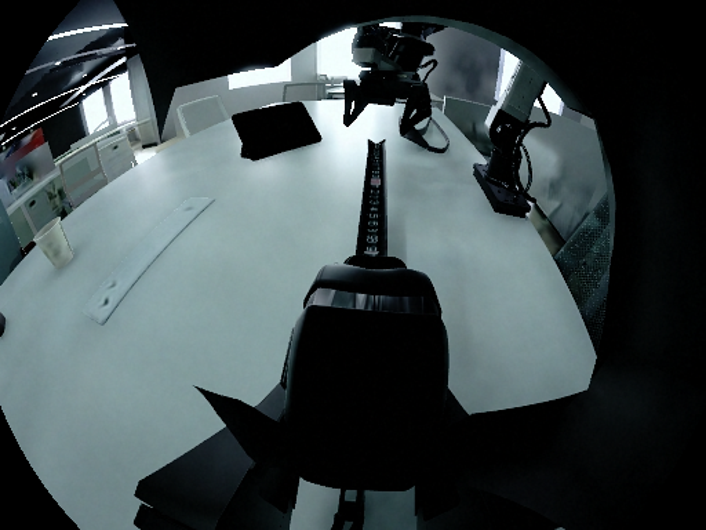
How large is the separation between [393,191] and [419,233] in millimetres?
131

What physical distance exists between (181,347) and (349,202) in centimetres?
31.1

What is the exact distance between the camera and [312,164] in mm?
535

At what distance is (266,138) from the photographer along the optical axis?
58.1 centimetres

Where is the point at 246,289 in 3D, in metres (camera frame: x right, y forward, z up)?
(-0.114, 0.262, -0.026)

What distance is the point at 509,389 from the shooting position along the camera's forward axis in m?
0.178

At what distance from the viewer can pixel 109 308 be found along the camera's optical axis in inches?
8.76

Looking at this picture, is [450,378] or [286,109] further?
[286,109]

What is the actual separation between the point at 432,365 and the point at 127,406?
260mm

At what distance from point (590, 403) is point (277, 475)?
9.9 centimetres

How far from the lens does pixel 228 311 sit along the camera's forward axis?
0.239 meters

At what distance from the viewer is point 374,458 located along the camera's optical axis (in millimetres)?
13

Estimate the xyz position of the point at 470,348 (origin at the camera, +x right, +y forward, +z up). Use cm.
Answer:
(10.7, 21.2, -7.5)

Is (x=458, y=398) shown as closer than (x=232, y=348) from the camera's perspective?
Yes

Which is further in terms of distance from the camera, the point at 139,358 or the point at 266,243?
the point at 266,243

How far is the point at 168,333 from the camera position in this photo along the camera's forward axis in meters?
0.212

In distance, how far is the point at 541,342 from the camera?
0.210m
